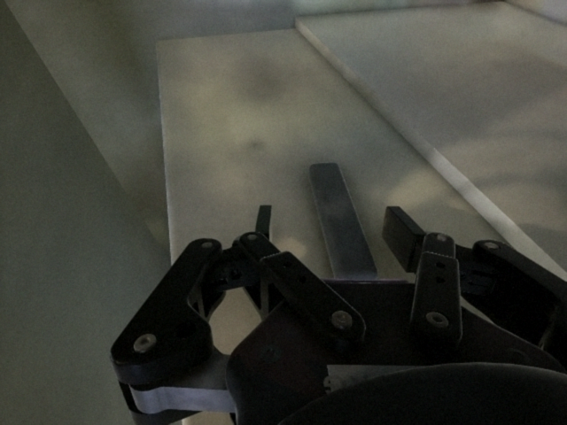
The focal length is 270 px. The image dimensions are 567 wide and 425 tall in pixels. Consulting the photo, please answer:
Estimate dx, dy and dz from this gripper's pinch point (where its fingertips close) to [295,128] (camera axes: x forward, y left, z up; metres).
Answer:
(0.084, 0.016, 0.081)

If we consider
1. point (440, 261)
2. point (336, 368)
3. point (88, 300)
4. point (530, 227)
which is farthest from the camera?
point (88, 300)

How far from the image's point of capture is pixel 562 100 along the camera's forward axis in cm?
27.2

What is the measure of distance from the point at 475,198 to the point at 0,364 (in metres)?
0.367

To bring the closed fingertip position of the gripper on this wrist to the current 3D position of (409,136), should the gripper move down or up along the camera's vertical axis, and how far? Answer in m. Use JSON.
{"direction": "up", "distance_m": 0.070}

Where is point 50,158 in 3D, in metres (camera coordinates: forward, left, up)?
(0.322, 0.276, 0.065)

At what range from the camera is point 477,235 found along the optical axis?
7.24 inches

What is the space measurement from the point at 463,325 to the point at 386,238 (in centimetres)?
8.4

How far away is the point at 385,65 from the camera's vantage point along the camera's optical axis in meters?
0.310

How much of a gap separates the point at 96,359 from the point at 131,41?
408 mm

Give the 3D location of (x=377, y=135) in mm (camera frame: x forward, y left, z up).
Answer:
(251, -87, 72)

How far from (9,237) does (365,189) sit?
303mm

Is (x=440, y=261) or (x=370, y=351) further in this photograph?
(x=440, y=261)

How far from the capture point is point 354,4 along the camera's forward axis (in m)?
0.417

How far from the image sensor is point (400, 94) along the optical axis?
271 mm

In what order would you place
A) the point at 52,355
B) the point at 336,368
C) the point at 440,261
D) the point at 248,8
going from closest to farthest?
the point at 336,368, the point at 440,261, the point at 52,355, the point at 248,8

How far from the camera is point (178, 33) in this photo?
37.6cm

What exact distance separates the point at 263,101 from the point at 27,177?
25.2cm

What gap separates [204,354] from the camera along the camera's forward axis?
2.77 inches

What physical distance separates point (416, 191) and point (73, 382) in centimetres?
36.9

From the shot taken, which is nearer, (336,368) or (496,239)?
(336,368)

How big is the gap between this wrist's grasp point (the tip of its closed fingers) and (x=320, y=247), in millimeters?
21

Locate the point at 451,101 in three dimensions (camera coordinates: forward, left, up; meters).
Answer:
(0.265, -0.164, 0.109)

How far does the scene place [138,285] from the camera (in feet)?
1.653

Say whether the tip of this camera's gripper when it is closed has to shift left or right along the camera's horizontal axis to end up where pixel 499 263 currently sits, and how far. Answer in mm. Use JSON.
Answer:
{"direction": "right", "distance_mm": 55}

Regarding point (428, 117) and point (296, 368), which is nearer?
point (296, 368)

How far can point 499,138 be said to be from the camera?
0.229m
